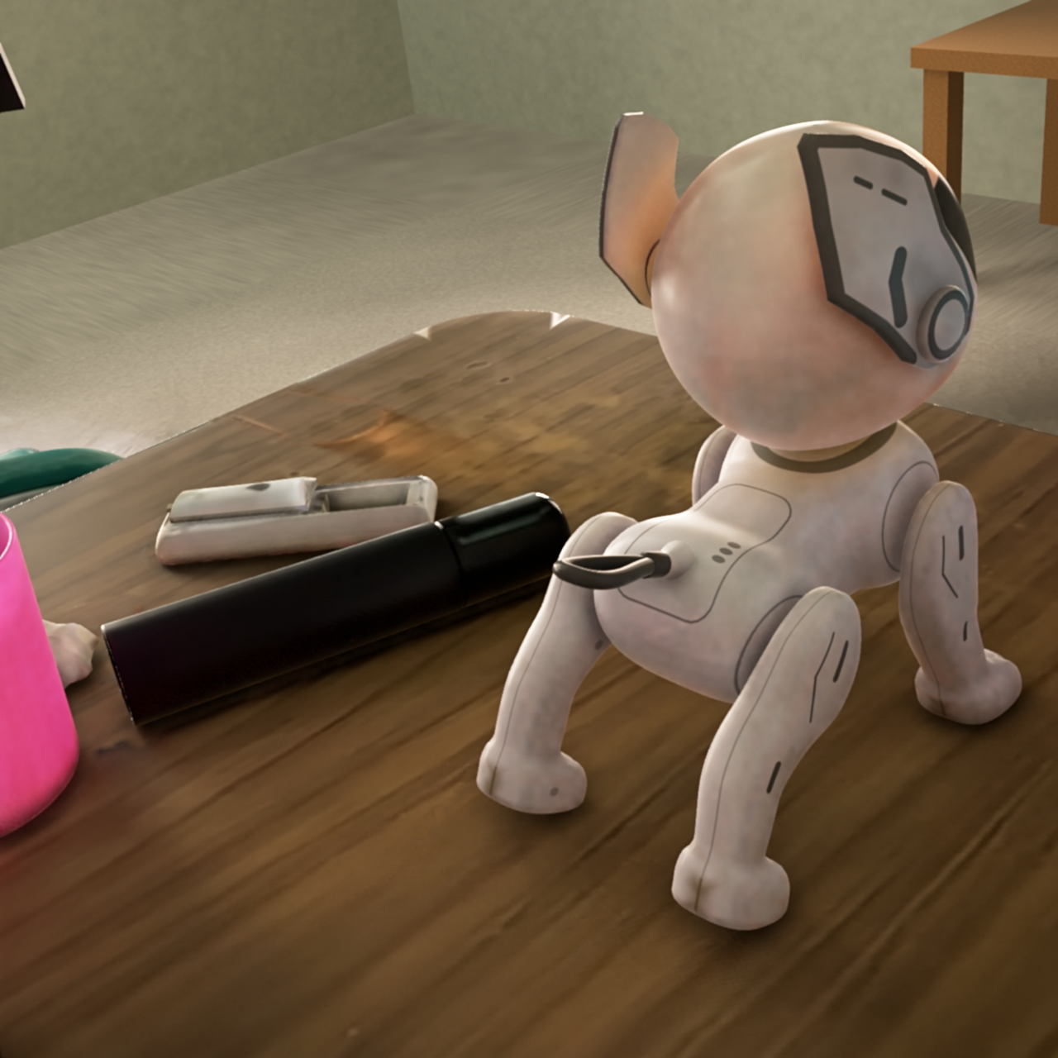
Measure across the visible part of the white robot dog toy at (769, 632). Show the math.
Physical span: about 21.3 cm
Endpoints: (709, 921), (876, 130)
Apparent span = sqrt((876 - 709)^2 + (921 - 130)^2) = 808 px
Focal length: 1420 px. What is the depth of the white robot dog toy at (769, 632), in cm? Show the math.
Distance from the camera = focal length * physical span / apparent span = 1420 * 21.3 / 808 = 37.4 cm
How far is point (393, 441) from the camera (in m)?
0.722
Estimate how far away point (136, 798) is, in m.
0.495
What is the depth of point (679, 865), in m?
0.396
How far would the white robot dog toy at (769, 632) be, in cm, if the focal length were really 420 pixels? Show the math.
Distance from the camera = focal length * physical span / apparent span = 420 * 21.3 / 808 = 11.1 cm
